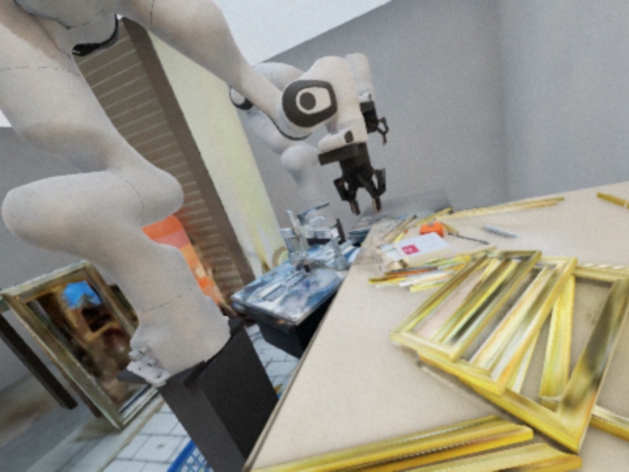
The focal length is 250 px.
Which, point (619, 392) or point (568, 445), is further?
point (619, 392)

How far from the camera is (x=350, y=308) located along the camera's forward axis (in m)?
0.535

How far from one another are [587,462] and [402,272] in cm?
38.6

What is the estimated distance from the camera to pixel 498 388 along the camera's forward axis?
0.241 meters

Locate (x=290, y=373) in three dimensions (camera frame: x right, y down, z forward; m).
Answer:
(-0.138, 0.943, 1.740)

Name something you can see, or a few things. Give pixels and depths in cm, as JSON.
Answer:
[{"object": "blue-grey machine", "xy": [274, 306], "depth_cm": 73.0}, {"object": "white carton box", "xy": [427, 251], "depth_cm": 59.7}]

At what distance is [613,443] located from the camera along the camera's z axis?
0.638 feet

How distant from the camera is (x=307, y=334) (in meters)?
0.734

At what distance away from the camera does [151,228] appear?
6.763ft

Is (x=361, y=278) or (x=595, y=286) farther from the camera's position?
(x=361, y=278)

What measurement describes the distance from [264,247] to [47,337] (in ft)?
4.584

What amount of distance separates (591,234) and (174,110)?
237.4 centimetres

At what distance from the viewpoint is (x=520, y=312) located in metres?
0.341

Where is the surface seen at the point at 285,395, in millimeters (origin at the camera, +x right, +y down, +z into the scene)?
(-39, 244, 389)

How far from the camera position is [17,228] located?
38.0cm

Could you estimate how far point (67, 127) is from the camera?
422mm

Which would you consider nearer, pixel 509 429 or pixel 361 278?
pixel 509 429

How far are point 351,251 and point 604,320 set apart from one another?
69.3cm
